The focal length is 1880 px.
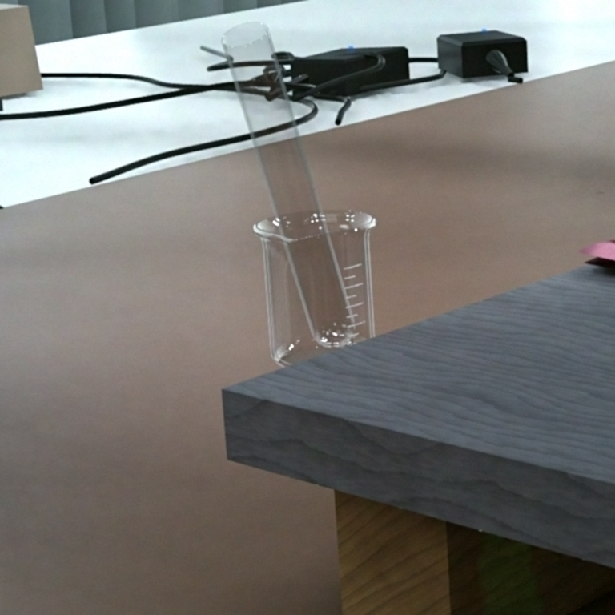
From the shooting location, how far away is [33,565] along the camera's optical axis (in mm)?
582

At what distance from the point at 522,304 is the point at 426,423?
0.113 meters

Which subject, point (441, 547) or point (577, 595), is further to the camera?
point (577, 595)

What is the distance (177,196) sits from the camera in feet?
3.788

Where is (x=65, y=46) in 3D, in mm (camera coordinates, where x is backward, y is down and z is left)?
(-2077, -289, 267)

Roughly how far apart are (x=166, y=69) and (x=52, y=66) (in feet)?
0.498

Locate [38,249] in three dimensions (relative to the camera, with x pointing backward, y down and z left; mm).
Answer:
(-1032, -32, 148)

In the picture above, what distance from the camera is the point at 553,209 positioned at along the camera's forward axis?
3.426ft

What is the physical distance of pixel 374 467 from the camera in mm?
461

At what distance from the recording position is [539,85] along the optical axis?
4.966ft

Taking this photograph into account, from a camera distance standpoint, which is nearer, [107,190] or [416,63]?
[107,190]

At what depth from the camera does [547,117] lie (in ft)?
4.445

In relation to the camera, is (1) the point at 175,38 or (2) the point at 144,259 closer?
(2) the point at 144,259

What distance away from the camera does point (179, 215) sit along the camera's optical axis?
3.605ft

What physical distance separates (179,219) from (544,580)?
605mm

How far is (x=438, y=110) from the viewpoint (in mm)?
1418

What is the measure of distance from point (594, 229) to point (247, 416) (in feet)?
1.734
